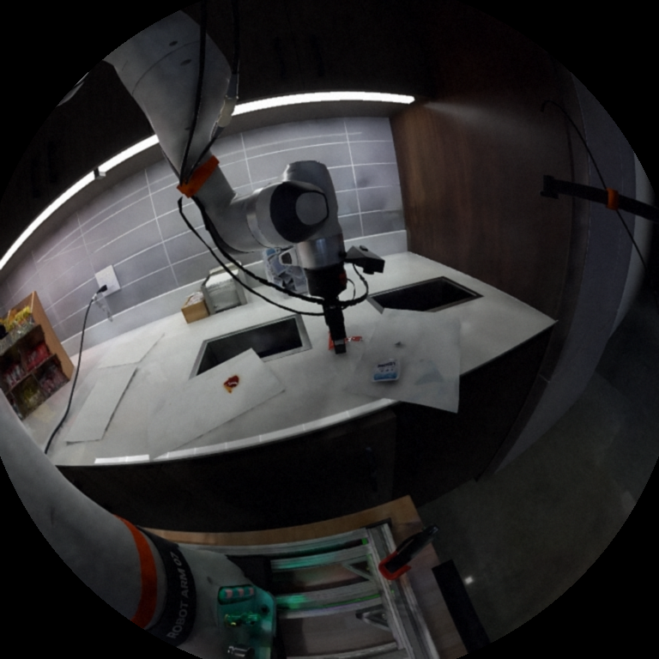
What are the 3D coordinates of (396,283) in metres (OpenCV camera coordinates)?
(0.208, -0.142, 0.724)

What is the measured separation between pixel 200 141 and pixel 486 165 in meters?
0.66

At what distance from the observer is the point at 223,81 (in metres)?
0.14

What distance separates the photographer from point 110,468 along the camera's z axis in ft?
0.97

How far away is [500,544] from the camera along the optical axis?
1.746 feet

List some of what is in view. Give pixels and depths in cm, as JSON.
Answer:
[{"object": "paper sheet", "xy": [432, 377], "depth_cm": 36.3}, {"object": "blue white wipe sachet", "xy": [379, 374], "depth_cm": 38.6}]

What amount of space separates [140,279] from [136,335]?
239mm

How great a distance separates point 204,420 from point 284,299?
48.2 cm

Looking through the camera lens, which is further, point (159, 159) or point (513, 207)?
point (159, 159)

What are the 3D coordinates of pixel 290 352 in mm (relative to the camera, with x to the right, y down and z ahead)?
(-81, 47, 499)

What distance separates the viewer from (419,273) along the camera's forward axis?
0.78 meters

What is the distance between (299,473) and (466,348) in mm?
378

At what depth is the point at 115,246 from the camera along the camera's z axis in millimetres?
696

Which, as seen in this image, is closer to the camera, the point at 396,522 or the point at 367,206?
the point at 396,522

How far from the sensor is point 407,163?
0.78 m

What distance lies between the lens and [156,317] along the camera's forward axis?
0.88 meters

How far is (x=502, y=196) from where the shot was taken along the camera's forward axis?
44.6 cm

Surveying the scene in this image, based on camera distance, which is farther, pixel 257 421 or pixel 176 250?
pixel 176 250
